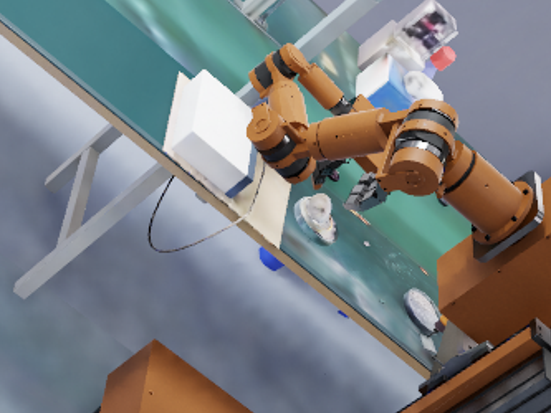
Q: Need depth of the round grey screw tray at 419,319 from the camera.
A: 376 cm.
Q: Need depth of the white box at 202,136 from the camera.
A: 338 cm.
Q: Need depth of pixel 148,104 from the camera.
A: 344 cm.
Q: Need depth of pixel 323,258 from the camera.
A: 361 cm.
Q: Need depth of pixel 225,10 from the camera.
A: 396 cm.
Q: Need depth of pixel 333,377 from the camera.
A: 486 cm.
